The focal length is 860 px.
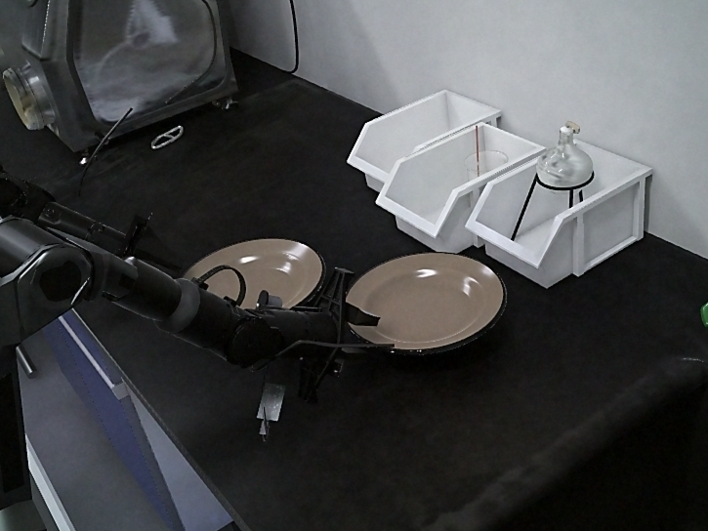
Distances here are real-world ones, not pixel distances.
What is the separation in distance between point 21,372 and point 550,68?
1921 mm

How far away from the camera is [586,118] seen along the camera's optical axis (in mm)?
1331

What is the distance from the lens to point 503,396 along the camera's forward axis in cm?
107.9

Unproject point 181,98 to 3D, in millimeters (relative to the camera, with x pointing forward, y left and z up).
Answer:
(1915, 380, 369)

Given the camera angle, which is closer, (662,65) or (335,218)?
(662,65)

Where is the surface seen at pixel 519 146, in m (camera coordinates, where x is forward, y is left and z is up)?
(1.408, -0.273, 0.196)

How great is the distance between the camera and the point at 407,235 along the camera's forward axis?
142.9 centimetres

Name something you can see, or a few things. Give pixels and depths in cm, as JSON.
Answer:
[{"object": "clear glass flask", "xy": [557, 172], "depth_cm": 123.1}, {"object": "empty white bin", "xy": [390, 142], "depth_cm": 157.5}]

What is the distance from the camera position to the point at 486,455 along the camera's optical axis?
1003mm

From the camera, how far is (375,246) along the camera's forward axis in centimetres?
141.7

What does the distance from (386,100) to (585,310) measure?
31.03 inches

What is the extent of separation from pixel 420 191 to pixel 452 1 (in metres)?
0.342

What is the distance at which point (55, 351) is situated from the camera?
2.327 metres

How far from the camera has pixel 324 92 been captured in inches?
78.73

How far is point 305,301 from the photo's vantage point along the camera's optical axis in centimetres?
122.8

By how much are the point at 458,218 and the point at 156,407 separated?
526 millimetres

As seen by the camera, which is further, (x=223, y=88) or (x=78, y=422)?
(x=78, y=422)

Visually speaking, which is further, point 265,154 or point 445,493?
point 265,154
